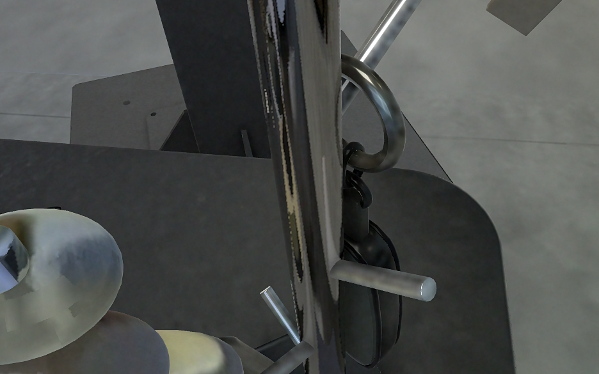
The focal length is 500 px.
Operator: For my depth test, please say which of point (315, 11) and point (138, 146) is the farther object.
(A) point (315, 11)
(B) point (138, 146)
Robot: B
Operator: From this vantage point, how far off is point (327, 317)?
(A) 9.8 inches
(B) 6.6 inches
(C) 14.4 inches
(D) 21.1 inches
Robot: B
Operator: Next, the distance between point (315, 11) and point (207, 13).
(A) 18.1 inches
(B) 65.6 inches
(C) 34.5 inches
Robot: A
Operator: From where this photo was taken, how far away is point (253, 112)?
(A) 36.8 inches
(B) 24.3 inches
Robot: B
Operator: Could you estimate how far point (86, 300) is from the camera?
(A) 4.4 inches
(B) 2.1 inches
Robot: A
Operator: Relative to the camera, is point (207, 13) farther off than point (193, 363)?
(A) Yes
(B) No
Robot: A
